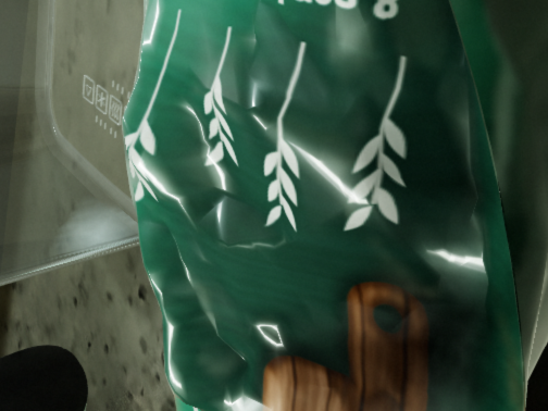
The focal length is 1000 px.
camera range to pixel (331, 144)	136 mm
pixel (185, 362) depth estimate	177 mm
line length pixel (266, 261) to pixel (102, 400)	199 mm
